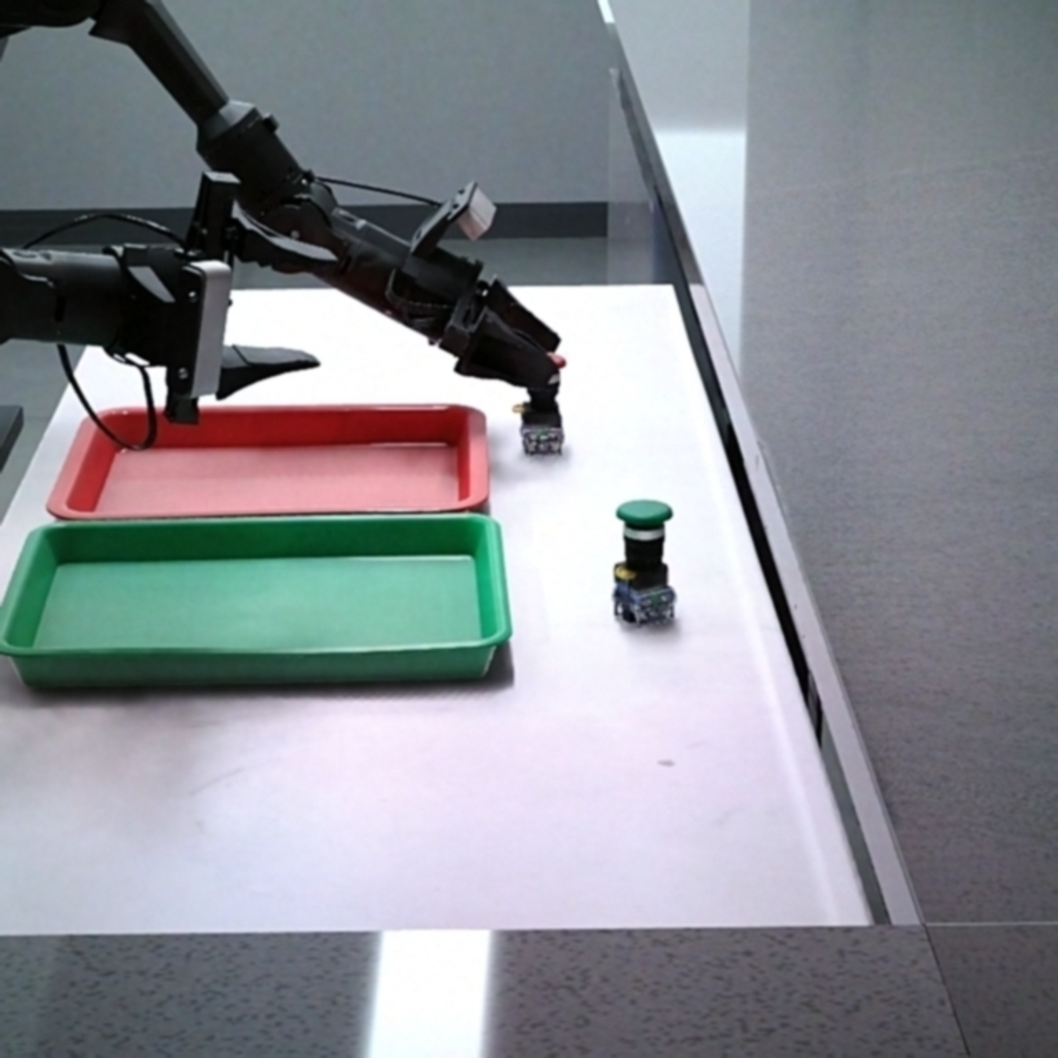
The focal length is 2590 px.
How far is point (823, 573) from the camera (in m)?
1.535
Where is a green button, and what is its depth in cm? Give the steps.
Pixel: (639, 571)
Edge pixels: (644, 498), (644, 626)
Span in pixels = 626 - 498 = 128 px
Real span ≈ 8.5 cm
Distance from the camera = focal length × real span / span in pixels = 2590 × 8.5 / 128 = 172.0 cm
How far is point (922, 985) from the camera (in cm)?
108.7
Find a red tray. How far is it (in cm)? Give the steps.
Pixel: (412, 438)
Edge pixels: (63, 464), (487, 456)
Span in pixels = √((487 - 63)² + (464 - 456)²) = 424 px
Real span ≈ 31.6 cm
Distance from the camera = focal length × real span / span in pixels = 2590 × 31.6 / 424 = 193.0 cm
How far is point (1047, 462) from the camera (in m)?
1.729
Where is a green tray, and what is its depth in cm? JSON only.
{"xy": [378, 601], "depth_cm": 174.9}
